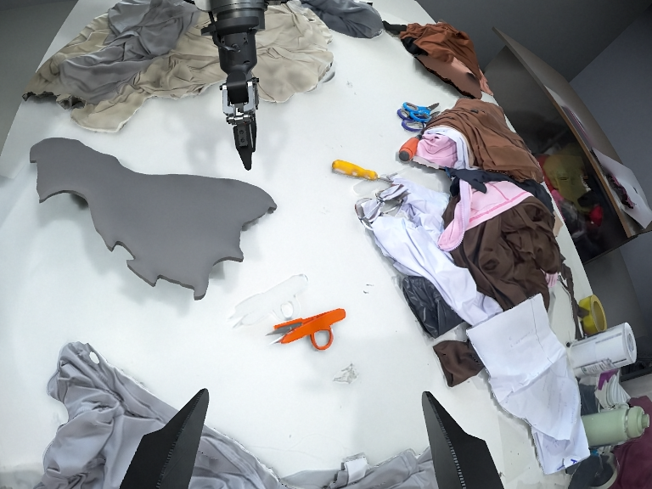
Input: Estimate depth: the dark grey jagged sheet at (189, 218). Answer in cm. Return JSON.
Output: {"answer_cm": 35.3}
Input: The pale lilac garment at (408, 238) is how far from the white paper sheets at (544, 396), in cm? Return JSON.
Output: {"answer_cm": 43.4}
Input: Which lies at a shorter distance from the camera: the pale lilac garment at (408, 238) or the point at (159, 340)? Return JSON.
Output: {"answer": "point at (159, 340)"}
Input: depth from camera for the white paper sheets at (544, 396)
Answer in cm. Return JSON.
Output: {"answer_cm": 51.2}
